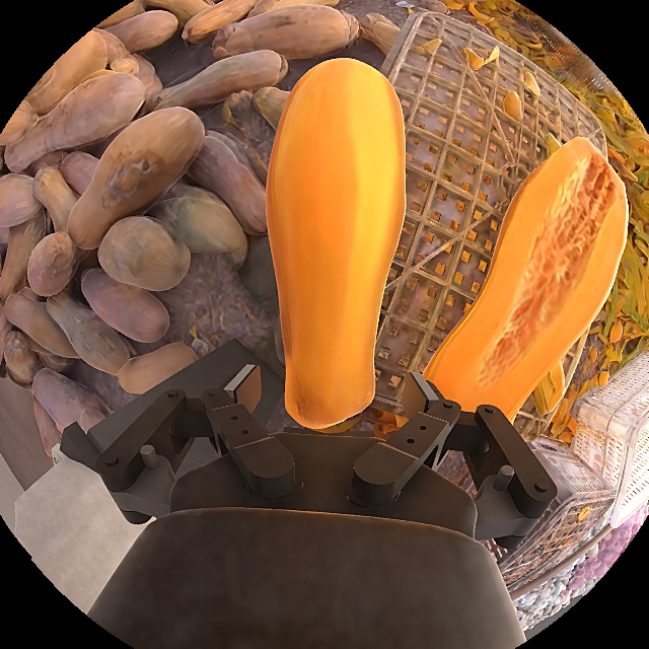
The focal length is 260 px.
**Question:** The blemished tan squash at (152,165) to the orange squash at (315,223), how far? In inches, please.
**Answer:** 13.7

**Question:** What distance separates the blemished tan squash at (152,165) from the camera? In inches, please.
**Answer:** 11.1

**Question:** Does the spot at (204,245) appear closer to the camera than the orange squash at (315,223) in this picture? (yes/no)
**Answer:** no

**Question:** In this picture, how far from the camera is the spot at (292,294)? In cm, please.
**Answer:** 17.0

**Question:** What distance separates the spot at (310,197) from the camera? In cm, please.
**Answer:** 13.3

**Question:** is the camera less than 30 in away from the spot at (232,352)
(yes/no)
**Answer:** yes

